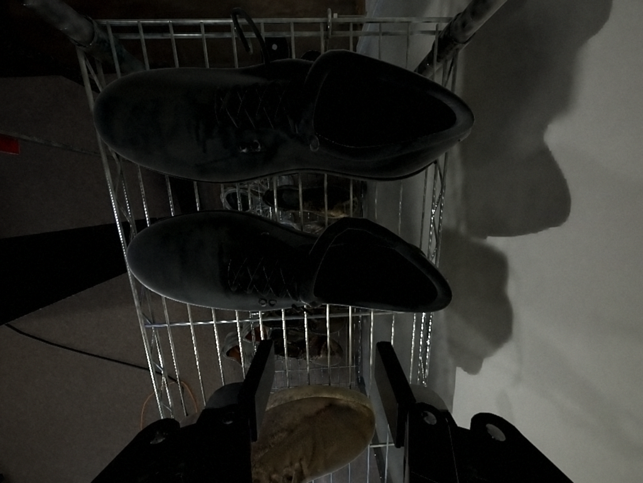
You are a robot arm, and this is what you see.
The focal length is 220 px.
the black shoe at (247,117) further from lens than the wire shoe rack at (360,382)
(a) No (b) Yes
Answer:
a
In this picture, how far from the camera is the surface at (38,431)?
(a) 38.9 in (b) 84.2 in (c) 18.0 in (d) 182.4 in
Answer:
a
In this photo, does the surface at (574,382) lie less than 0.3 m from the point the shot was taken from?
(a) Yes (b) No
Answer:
a
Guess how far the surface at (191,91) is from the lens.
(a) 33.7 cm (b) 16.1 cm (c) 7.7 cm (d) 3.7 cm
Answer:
b
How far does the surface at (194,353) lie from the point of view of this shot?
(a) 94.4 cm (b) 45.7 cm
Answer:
a
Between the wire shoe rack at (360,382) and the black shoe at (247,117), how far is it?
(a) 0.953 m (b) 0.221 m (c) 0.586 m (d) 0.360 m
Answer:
a
